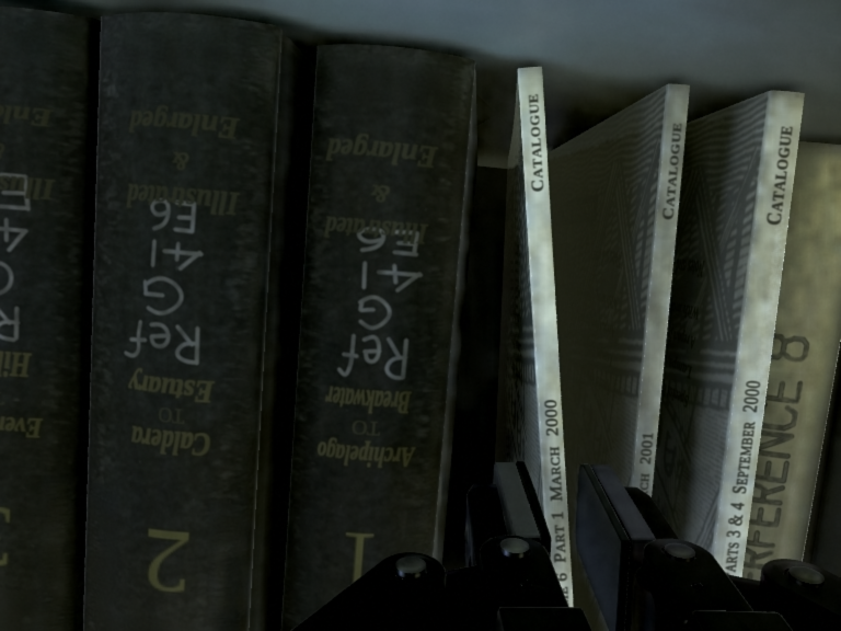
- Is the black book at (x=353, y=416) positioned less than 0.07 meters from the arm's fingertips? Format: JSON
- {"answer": true}
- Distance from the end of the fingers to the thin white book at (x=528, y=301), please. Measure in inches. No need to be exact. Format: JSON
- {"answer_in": 2}
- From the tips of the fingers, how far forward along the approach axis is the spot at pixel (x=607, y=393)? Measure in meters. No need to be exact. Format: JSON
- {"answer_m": 0.05}
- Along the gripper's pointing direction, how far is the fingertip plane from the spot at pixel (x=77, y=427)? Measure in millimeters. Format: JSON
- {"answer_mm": 13}
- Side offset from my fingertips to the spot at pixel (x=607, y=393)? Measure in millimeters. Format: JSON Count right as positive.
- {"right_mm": 25}
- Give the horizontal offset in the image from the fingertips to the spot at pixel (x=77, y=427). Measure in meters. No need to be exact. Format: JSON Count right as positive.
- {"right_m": -0.12}
